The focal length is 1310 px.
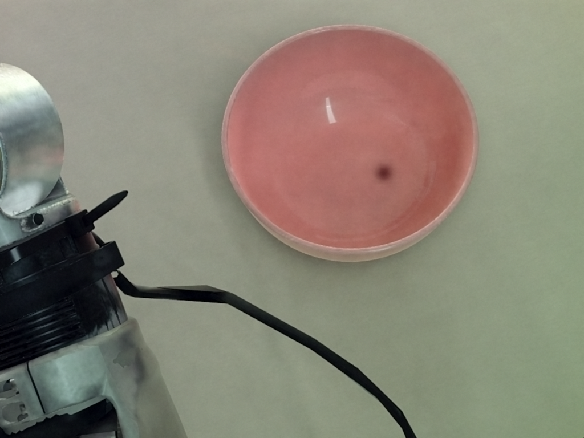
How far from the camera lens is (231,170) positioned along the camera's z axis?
0.667 m

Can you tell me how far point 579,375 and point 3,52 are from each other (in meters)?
0.375

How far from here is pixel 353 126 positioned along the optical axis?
734 mm

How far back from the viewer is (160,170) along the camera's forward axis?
73.2 centimetres

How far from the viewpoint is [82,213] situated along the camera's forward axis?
17.89 inches

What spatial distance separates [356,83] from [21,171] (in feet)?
1.033

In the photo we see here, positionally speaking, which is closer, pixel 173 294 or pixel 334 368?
pixel 173 294

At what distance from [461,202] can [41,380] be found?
1.106ft

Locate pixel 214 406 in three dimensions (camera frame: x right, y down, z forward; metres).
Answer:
(-0.040, 0.097, 0.677)

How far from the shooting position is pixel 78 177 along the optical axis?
2.398 ft

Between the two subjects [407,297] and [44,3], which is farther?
[44,3]

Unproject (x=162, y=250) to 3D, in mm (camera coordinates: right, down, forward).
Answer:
(-70, 17, 713)

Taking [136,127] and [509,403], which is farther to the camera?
[136,127]

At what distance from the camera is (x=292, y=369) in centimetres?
68.5

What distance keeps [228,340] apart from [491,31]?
242 mm

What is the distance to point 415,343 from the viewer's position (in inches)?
27.16

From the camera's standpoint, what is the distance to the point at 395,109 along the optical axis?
2.392ft
